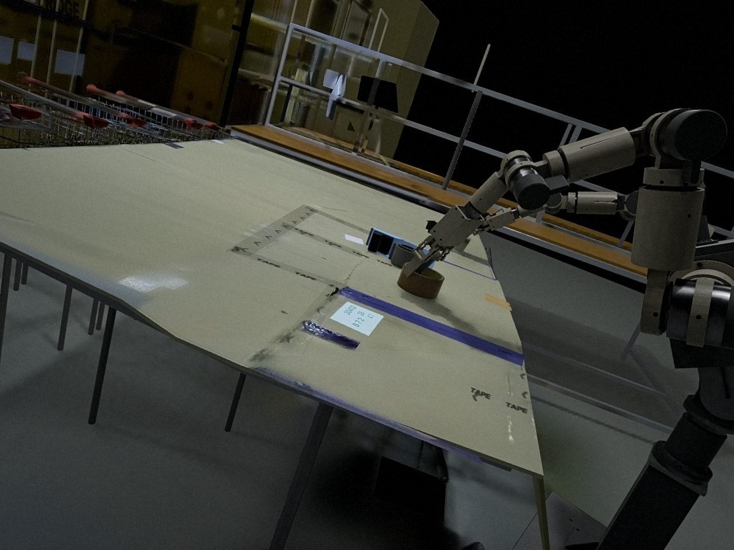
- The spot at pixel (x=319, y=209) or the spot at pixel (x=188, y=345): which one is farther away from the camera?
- the spot at pixel (x=319, y=209)
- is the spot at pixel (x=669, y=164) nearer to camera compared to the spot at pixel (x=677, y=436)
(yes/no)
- yes
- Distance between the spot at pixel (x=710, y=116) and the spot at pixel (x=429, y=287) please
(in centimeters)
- 59.2 centimeters
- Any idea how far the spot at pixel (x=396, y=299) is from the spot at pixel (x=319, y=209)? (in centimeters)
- 66.8 centimeters
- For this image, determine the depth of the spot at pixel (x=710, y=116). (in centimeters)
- 79.2 centimeters
